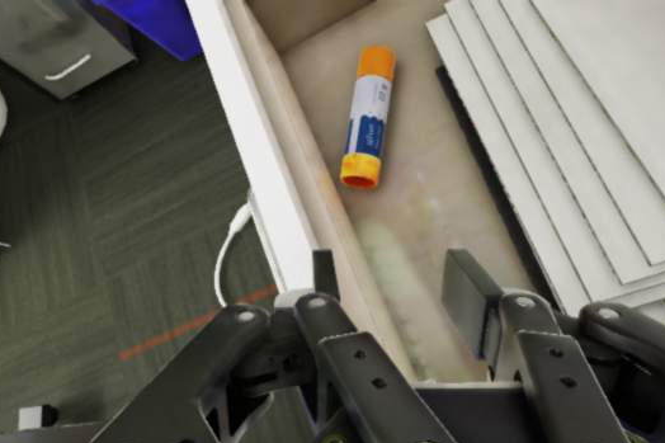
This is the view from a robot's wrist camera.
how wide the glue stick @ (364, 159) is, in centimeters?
about 2.5 cm

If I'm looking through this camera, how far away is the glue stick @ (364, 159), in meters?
about 0.323 m

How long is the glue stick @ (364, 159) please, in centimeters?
about 8.2 cm

